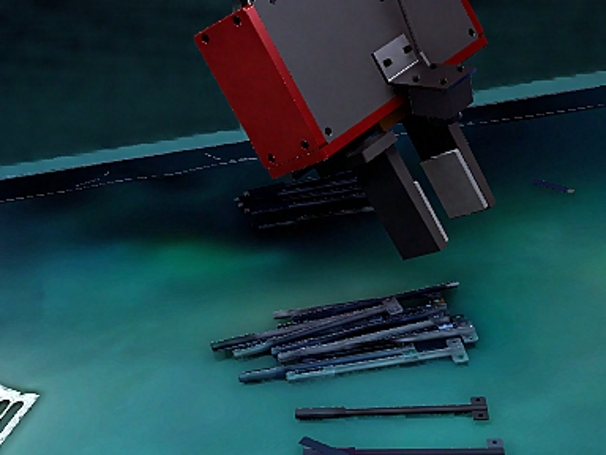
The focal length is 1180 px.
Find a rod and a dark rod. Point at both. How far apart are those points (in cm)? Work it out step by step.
Rod: at (452, 351), depth ≈ 61.0 cm
Dark rod: at (325, 413), depth ≈ 58.1 cm
Difference across the image ≈ 7.4 cm
Depth difference = 61.0 − 58.1 = 2.9 cm
Straight-line distance = √(difference across the image² + depth difference²) = √(7.4² + 2.9²) = 7.9 cm
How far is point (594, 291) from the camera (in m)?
0.644
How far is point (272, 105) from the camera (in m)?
0.574
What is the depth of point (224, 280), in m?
0.699
